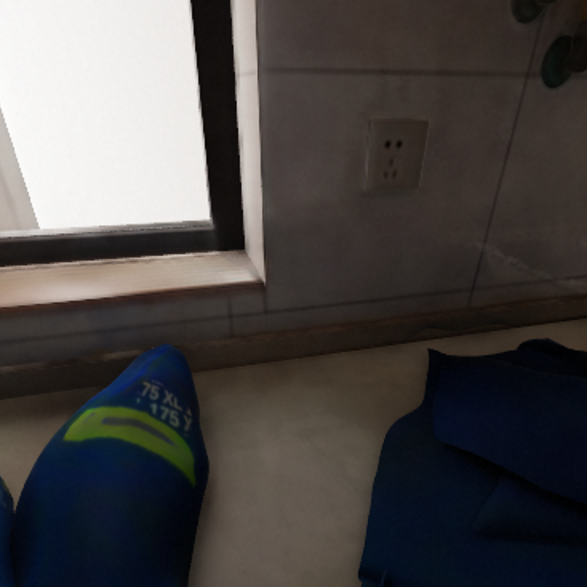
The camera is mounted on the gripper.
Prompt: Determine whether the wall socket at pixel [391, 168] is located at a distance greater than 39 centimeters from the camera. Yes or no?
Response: Yes.

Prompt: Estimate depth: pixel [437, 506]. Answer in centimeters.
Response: I'd estimate 38.6 centimeters.

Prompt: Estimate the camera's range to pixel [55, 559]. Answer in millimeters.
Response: Looks like 277 millimeters.

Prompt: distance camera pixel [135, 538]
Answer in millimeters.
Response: Around 306 millimeters.

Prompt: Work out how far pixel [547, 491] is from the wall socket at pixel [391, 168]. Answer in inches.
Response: The distance is about 17.5 inches.

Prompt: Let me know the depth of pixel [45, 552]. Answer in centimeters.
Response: That's 28.2 centimeters.

